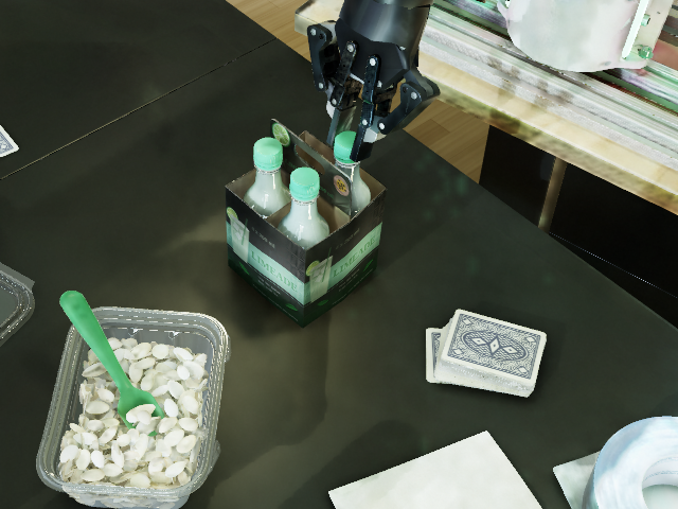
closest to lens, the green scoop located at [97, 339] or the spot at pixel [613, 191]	The green scoop located at [97, 339].
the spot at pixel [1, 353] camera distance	100.3cm.
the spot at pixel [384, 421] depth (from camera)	97.1cm.
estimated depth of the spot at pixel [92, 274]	107.2cm.
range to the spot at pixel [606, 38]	114.8cm.
